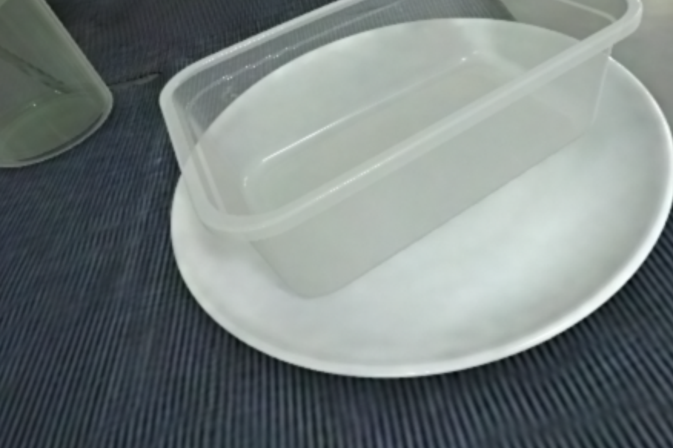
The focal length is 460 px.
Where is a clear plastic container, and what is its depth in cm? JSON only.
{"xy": [463, 40], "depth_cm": 22.8}
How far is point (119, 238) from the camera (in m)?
0.210
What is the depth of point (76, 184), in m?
0.244
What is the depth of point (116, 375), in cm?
16.1
